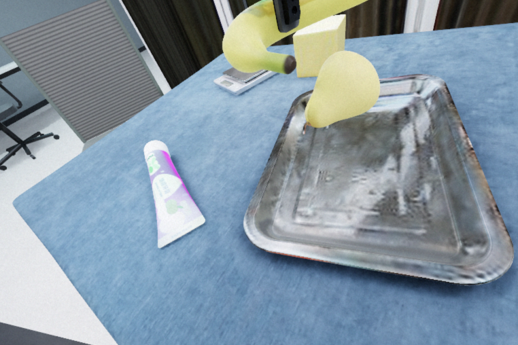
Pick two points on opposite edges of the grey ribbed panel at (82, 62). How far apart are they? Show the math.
Physical span ~ 49.8 cm
Endpoints: (40, 92), (127, 31)
Span in the image = sqrt((127 - 40)**2 + (92 - 31)**2) = 106 px
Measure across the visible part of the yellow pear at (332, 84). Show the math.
Physical span ~ 7.0 cm
Endpoints: (324, 61), (345, 118)
Span in the image = sqrt((345 - 324)**2 + (118 - 61)**2) = 61 px
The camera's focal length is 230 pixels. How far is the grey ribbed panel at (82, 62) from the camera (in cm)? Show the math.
Distance from the camera = focal length * physical span / span in the image = 230 * 49.8 / 106 = 108.1 cm
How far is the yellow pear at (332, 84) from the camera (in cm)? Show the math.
Distance from the camera = focal length * physical span / span in the image = 230 * 7.0 / 61 = 26.4 cm
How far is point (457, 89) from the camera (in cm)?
28.4
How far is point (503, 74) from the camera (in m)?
0.281
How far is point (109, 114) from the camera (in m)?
1.229
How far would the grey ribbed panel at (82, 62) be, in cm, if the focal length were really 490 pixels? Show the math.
Distance from the camera = focal length * physical span / span in the image = 490 * 49.8 / 106 = 230.2 cm
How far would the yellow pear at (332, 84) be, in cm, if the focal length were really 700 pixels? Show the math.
Distance from the camera = focal length * physical span / span in the image = 700 * 7.0 / 61 = 80.3 cm
